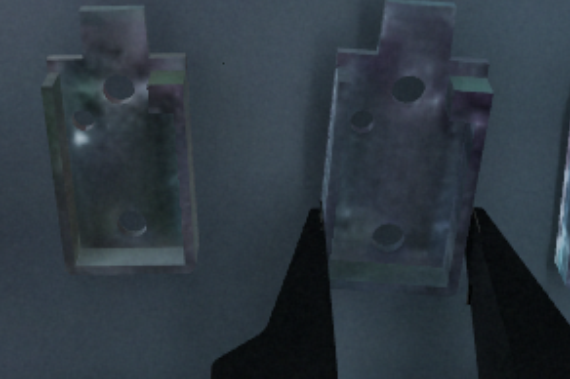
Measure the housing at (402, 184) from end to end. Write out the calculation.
Physical size ≈ 3.8 cm
Edge pixels: (391, 292), (422, 0)
Apparent size = √((422 - 391)² + (292 - 0)²) = 294 px
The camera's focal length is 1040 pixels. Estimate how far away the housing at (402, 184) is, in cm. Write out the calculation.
Depth = focal length × physical size / apparent size = 1040 × 3.8 / 294 = 13.4 cm
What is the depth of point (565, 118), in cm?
14.6
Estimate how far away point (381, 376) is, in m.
0.166
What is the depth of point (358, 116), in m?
0.146
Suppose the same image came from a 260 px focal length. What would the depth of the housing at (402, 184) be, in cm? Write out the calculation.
Depth = focal length × physical size / apparent size = 260 × 3.8 / 294 = 3.4 cm
